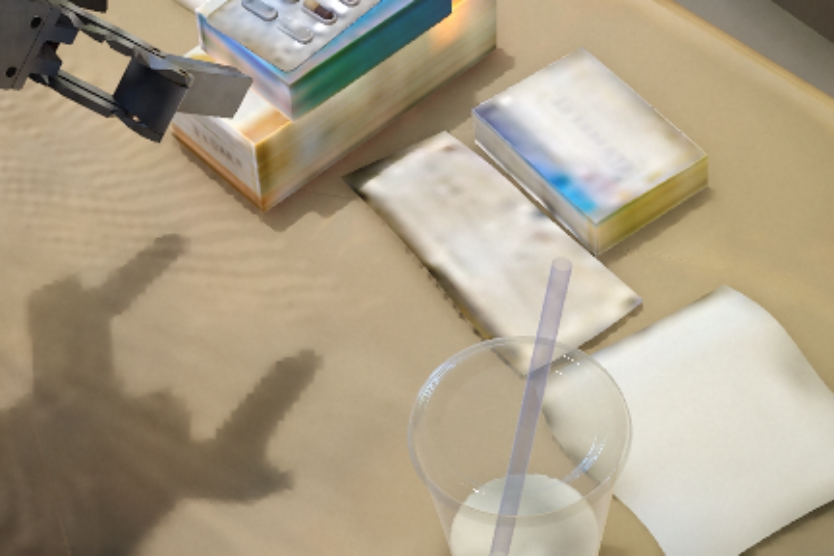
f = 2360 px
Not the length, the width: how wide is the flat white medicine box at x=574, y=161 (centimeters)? 10.4 cm
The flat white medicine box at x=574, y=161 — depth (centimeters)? 117.1 cm
